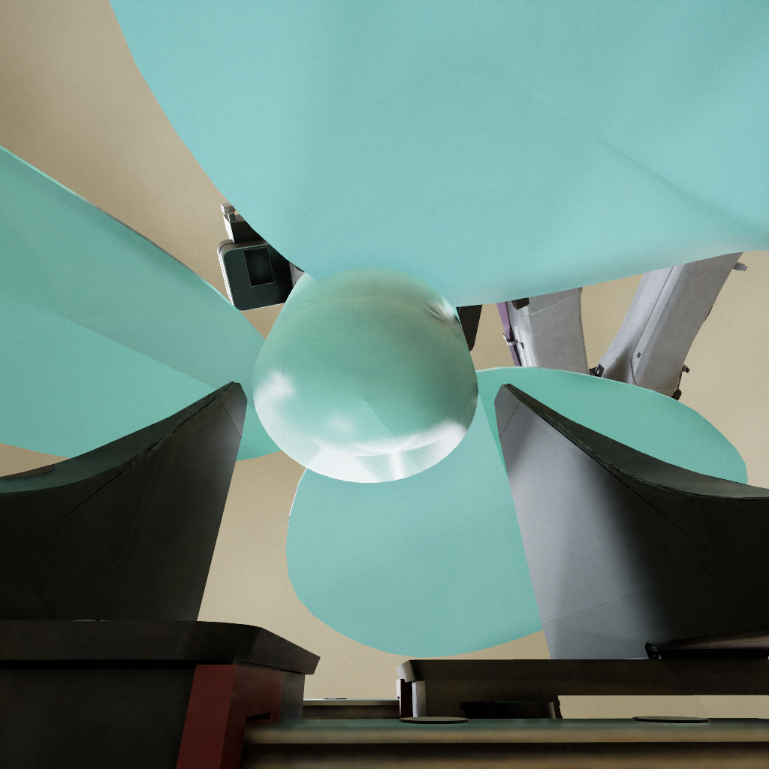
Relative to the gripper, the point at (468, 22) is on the right.
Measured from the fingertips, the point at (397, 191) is two inches away.
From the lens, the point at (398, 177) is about five inches away.
